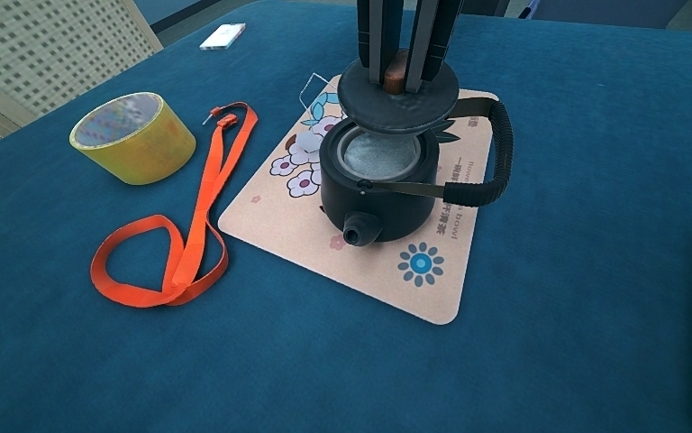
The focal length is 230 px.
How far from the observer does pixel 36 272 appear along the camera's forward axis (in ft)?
0.66

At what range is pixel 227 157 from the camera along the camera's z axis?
0.26 meters

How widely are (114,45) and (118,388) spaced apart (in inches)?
36.88

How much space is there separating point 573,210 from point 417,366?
0.17 metres

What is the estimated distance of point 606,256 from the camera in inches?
6.26

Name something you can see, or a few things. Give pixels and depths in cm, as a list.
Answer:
- black kettle (394, 207): 14.3 cm
- orange lanyard (174, 280): 17.1 cm
- yellow tape roll (123, 147): 21.0 cm

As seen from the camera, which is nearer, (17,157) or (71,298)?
(71,298)

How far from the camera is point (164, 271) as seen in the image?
0.623 feet

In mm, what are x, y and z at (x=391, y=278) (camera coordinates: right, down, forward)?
(33, 45, 164)

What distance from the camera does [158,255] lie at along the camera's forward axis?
0.20 metres

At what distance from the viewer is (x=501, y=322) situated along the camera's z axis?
145mm

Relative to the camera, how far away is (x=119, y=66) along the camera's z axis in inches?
26.12

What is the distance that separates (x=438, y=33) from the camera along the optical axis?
86 millimetres

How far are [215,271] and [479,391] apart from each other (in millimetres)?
190

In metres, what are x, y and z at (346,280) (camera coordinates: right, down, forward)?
(0.000, 0.047, 0.167)

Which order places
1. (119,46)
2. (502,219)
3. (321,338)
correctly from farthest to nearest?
(119,46) → (502,219) → (321,338)

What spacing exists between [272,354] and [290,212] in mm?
109
